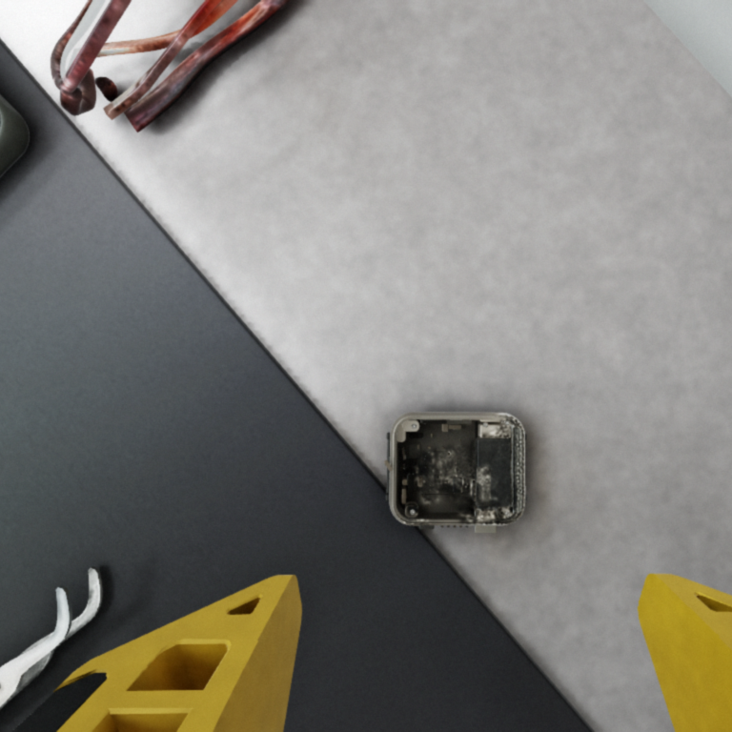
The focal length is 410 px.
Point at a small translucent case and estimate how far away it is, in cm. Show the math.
Pixel: (421, 463)
Edges: (387, 472), (524, 472)
Span in the image = 524 - 387 = 137 px
True span ≈ 4.4 cm
Depth = focal length · true span / span in the image = 410 · 4.4 / 137 = 13.2 cm
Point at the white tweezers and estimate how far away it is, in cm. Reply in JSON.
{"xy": [18, 666], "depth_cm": 12.7}
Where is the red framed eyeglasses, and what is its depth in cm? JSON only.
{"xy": [74, 42], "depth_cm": 12.5}
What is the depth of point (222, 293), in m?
0.143
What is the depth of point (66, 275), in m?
0.140
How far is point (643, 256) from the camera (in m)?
0.141
